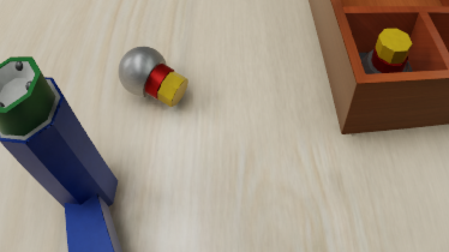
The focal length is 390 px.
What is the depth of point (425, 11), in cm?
24.7
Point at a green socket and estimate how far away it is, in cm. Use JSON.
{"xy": [12, 90], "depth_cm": 14.1}
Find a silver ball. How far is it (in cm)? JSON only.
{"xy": [139, 66], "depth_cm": 23.6}
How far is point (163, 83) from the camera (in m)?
0.241
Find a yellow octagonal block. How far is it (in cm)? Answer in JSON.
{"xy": [169, 93], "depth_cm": 24.1}
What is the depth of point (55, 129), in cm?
14.7
